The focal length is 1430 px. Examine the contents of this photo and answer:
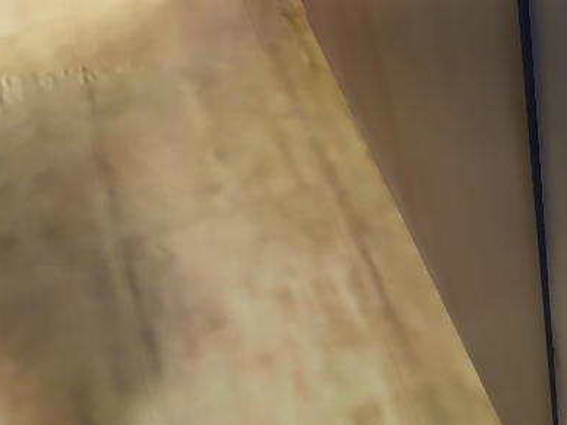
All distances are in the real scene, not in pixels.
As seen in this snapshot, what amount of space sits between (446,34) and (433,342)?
1.089 feet

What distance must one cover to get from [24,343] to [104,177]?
158mm

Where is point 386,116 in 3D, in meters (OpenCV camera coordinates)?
(0.047, -0.044, 0.657)

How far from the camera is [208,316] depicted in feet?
2.734

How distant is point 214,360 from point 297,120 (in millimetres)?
226

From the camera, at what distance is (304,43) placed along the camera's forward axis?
3.422 ft

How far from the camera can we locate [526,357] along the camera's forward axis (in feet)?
1.628

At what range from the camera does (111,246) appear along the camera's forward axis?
0.901 metres

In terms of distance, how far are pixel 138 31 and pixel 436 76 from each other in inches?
24.08

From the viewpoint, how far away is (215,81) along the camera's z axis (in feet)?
3.365

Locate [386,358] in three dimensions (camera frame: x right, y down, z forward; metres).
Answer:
(0.057, 0.080, 0.780)

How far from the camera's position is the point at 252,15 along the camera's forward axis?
3.564 feet

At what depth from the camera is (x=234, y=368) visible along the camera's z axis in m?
0.795

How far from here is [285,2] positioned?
1.092 metres

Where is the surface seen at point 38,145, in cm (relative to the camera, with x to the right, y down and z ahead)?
(-17.1, -4.7, 100.3)

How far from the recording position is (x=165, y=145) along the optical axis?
3.200 feet
